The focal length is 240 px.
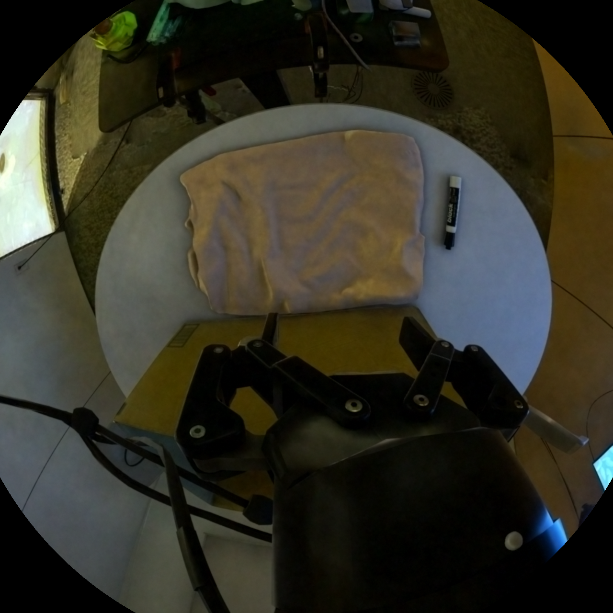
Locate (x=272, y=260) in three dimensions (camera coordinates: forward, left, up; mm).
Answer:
(374, 54, 73)

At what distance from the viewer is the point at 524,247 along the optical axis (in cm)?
33.4

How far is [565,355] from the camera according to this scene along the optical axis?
816 mm

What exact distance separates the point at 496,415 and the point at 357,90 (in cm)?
117.9

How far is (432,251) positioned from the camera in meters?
0.362

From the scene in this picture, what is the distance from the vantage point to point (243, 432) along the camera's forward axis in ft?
0.223

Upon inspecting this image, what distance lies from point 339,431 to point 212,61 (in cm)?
46.0

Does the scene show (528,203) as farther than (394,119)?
Yes

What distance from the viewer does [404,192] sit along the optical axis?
298 mm

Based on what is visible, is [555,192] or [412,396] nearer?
[412,396]

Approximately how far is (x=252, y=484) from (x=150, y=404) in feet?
1.114

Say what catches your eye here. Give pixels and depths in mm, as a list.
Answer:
- marker [453, 193]: 298 mm
- pink towel [249, 232]: 362 mm

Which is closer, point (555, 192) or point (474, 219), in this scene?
point (474, 219)

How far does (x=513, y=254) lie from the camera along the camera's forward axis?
0.344 metres

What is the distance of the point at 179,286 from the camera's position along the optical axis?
0.423 meters

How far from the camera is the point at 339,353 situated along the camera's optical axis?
32.6 cm

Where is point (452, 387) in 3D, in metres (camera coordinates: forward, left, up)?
(0.237, -0.171, -0.095)

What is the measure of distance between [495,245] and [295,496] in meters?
0.489
